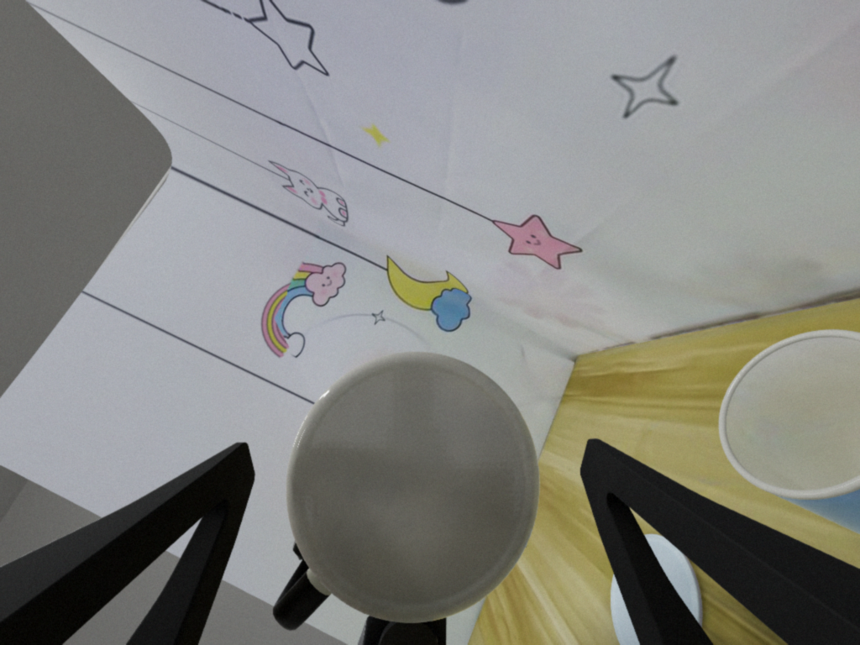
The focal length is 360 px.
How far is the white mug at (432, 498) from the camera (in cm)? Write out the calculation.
Real size ≈ 8.1 cm
Endpoints: (286, 484), (537, 509)
Apparent size = √((537 - 286)² + (509 - 484)²) = 252 px
Distance from the camera = focal length · real size / apparent size = 360 · 8.1 / 252 = 11.6 cm
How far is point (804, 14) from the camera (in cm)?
14.9
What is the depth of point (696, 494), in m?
0.07
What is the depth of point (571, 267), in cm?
42.6
